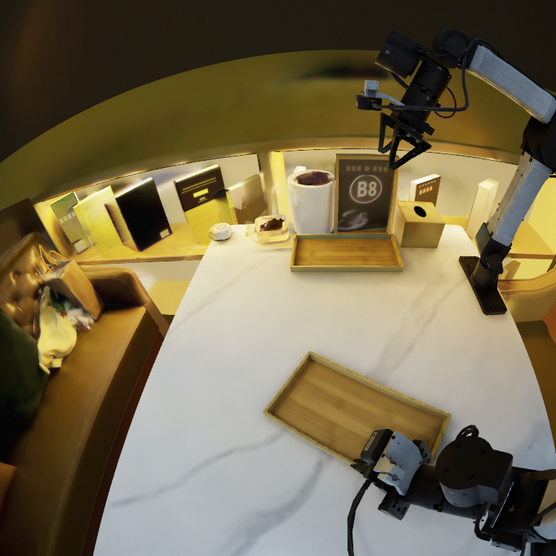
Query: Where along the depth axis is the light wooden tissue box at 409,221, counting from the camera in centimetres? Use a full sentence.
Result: The z-distance from the camera to the light wooden tissue box at 409,221 is 64.0 centimeters.
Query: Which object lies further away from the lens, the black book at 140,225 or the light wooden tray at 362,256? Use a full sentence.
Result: Of the black book at 140,225 and the light wooden tray at 362,256, the one sitting further away is the black book.
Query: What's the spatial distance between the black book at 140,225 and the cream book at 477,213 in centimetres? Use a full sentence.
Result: The actual distance between the black book at 140,225 and the cream book at 477,213 is close to 130.5 centimeters.
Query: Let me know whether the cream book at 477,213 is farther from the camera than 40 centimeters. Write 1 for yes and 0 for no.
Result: 1
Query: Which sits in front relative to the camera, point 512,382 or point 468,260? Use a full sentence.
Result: Of the two, point 512,382 and point 468,260, the one nearest the camera is point 512,382.
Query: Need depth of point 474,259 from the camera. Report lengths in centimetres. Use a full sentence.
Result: Seen from the camera, point 474,259 lies at a depth of 61.3 centimeters.
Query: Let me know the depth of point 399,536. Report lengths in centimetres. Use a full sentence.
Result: Point 399,536 is at a depth of 24.0 centimeters.
